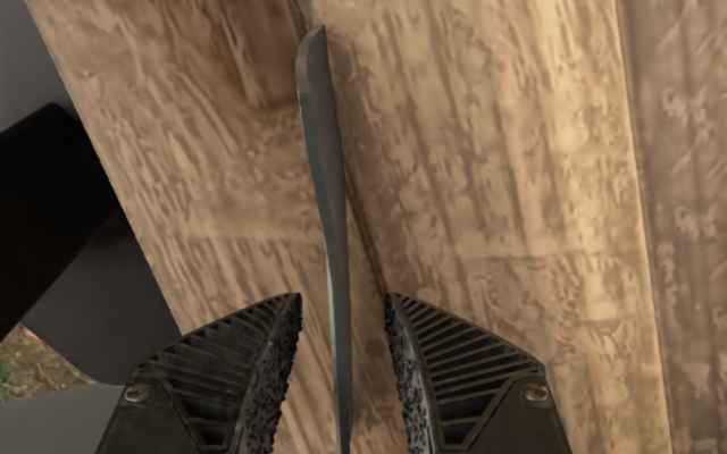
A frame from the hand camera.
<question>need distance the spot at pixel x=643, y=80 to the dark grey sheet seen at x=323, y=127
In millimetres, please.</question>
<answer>Just about 98 millimetres.</answer>
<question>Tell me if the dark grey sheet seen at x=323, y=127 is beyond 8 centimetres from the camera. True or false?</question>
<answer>true</answer>
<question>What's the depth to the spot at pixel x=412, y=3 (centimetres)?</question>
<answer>19.3 centimetres or so.</answer>
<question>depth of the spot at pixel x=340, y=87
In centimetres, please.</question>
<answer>Looks like 20.3 centimetres.</answer>
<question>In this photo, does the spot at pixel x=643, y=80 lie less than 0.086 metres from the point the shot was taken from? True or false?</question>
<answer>false</answer>
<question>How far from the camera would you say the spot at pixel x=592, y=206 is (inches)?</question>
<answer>8.6 inches or so.</answer>
